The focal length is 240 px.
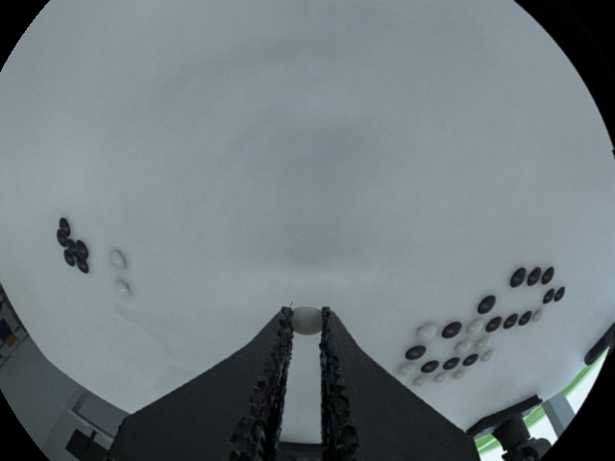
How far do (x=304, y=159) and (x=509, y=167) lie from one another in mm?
123

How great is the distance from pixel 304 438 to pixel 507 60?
0.450 metres

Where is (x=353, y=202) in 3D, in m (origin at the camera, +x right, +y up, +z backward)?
(0.023, 0.014, -0.117)

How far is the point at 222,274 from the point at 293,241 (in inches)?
1.98

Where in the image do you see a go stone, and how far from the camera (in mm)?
(310, 323), 90 mm

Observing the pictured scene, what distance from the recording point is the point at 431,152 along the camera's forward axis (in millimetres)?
104

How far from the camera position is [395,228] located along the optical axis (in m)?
0.121

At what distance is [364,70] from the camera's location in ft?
0.299

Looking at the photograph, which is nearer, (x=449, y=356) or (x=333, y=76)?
(x=333, y=76)

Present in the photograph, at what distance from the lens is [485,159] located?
0.103m

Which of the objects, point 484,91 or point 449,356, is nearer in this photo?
point 484,91

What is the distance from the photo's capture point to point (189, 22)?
0.080 m

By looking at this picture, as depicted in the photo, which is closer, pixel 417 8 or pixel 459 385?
pixel 417 8

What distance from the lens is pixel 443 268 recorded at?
5.12 inches

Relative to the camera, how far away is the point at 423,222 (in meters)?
0.119

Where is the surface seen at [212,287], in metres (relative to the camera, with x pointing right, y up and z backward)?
(-0.061, -0.037, -0.142)

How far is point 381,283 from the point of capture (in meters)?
0.135

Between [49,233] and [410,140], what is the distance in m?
0.313
